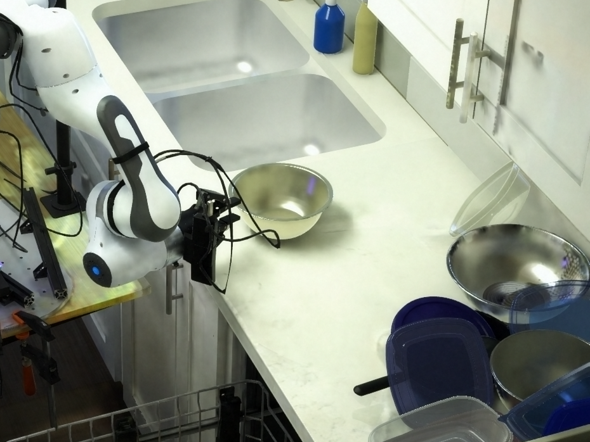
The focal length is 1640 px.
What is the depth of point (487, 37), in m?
2.539
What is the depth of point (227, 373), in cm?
319.0
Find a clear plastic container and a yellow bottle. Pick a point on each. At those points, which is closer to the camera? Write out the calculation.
Clear plastic container: pixel (509, 198), depth ≈ 306.2 cm
Yellow bottle: pixel (370, 29), depth ≈ 359.3 cm
Compare the depths: 306.2 < 359.3
Closer to the camera: clear plastic container
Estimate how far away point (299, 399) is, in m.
2.770
